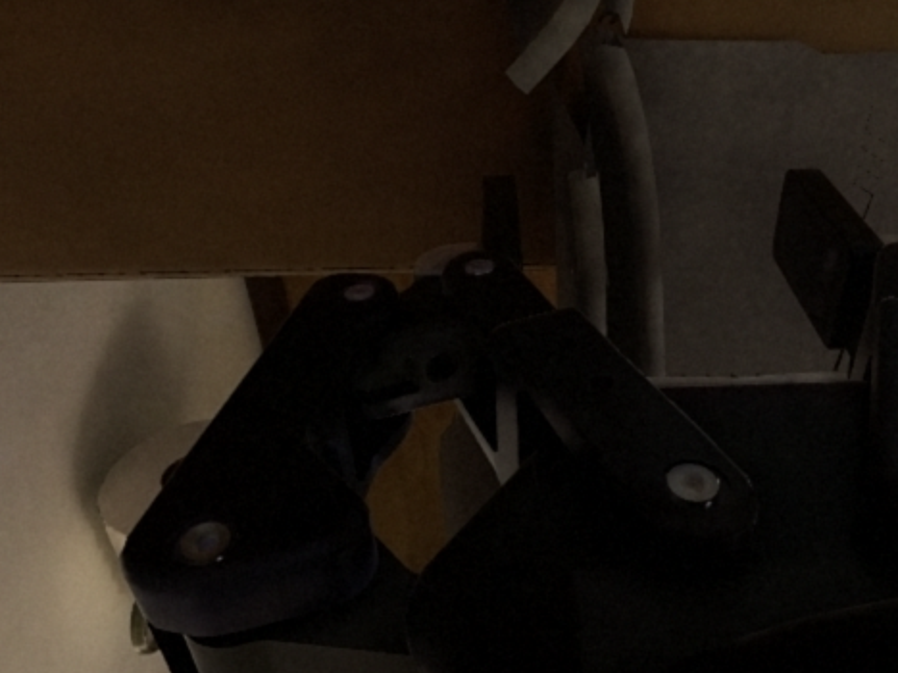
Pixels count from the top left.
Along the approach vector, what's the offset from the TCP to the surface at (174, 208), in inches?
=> 1.1
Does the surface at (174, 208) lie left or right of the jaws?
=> left
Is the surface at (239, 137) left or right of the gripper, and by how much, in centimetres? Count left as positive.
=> +9.4
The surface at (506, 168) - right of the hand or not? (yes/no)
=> no
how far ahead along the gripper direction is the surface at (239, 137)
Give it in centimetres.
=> 2.7
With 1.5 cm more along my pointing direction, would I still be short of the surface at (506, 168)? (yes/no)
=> yes
